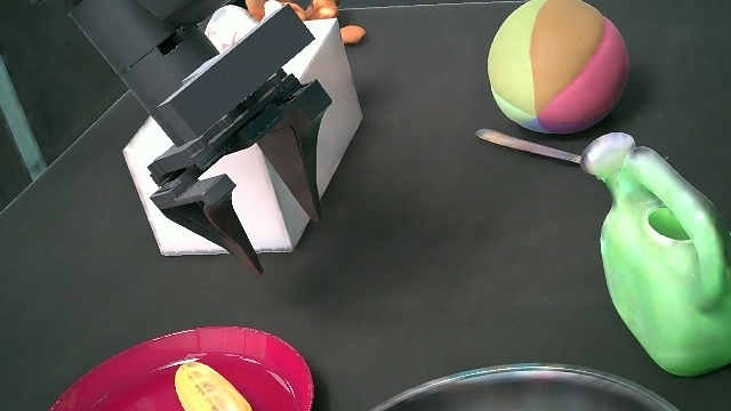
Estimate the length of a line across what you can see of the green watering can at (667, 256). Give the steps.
Physical size ≈ 13.9 cm
Edge pixels: (643, 146), (694, 375)
Size in the image = √((694 − 643)² + (375 − 146)²) = 235 px
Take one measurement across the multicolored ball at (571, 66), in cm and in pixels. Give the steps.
Physical size ≈ 10.9 cm
Edge pixels: (487, 66), (629, 66)
Size in the image = 629 − 487 = 142 px
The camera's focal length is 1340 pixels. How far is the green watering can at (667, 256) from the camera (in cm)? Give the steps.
Distance = focal length × physical size / size in the image = 1340 × 13.9 / 235 = 79.3 cm
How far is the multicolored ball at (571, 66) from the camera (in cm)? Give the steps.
Distance = focal length × physical size / size in the image = 1340 × 10.9 / 142 = 102.9 cm
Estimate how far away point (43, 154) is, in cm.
224.6
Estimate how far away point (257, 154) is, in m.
0.979
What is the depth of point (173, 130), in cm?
80.6
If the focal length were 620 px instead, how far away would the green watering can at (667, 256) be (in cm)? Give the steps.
Distance = focal length × physical size / size in the image = 620 × 13.9 / 235 = 36.7 cm
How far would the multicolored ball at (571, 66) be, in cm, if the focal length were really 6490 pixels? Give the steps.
Distance = focal length × physical size / size in the image = 6490 × 10.9 / 142 = 498.2 cm
